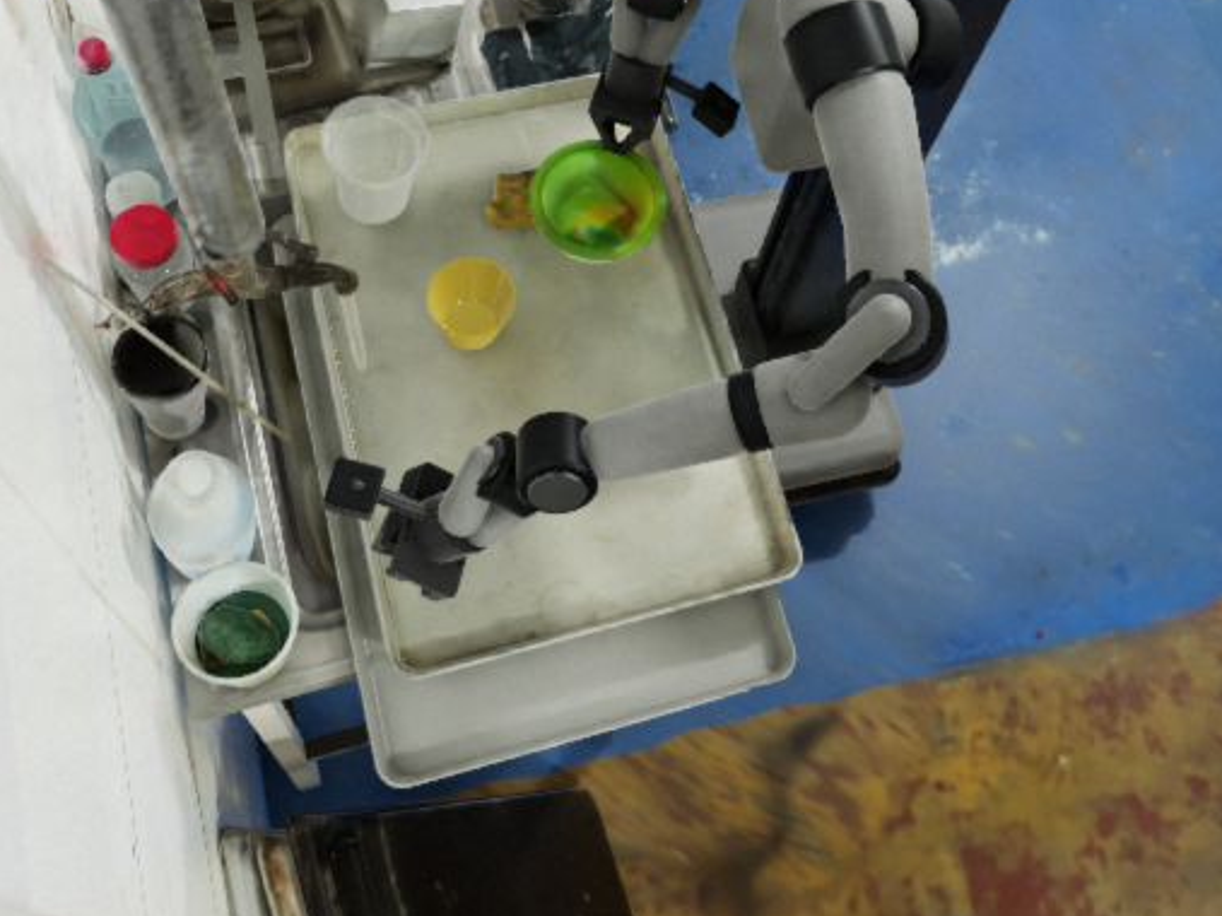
Does the clear plastic cup at x=350, y=143 fit in 0.073m of space side to side? Answer yes or no.

No

Is the green bowl at x=594, y=210 more than 0.07m in width? Answer yes or no.

Yes

Give me the range from the camera to the green bowl at x=594, y=210. Tell me briefly.

Roughly 1.64m from the viewpoint.

Where along the depth axis is the clear plastic cup at x=350, y=143, counting from the camera? Tell me briefly.

1.65m or so.

